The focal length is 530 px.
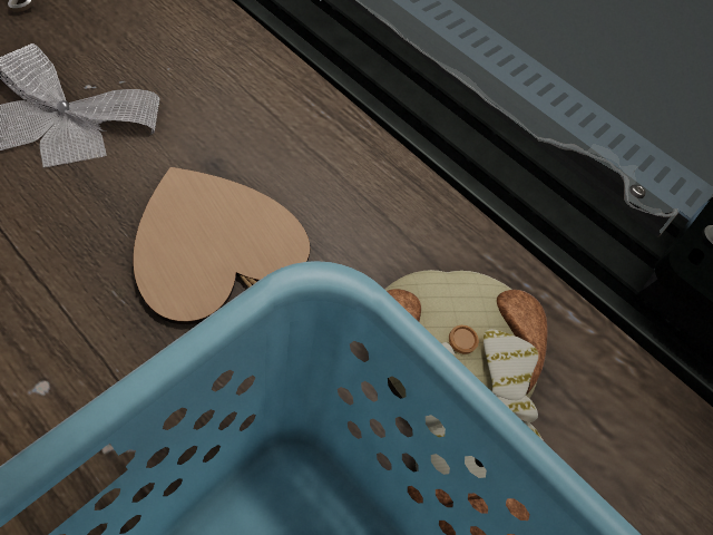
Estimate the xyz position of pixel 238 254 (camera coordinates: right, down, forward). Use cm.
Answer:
(-5.1, -0.6, 23.2)

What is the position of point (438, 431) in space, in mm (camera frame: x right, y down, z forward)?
(30, 61, 198)

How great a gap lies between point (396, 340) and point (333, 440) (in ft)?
0.23

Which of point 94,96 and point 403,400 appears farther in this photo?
point 94,96

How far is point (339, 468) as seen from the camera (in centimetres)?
19.4

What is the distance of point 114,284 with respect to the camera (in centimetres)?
21.8

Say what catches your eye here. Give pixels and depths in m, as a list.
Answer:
- wooden heart ornament (199, 212): 0.239 m
- light blue plastic basket (293, 397): 0.177 m
- white bow ornament (38, 77): 0.254 m

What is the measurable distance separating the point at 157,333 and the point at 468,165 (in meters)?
0.19

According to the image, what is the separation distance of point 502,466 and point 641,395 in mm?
139

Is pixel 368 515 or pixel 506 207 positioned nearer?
pixel 368 515

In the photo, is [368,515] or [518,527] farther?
[368,515]

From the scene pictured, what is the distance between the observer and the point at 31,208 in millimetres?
229

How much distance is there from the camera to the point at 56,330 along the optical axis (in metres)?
0.20

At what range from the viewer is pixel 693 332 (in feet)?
0.83

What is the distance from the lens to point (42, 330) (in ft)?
0.67

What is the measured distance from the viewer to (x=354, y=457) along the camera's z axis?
7.26 inches

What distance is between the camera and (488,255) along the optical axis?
0.26 meters

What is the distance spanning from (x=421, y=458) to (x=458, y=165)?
17.6 cm
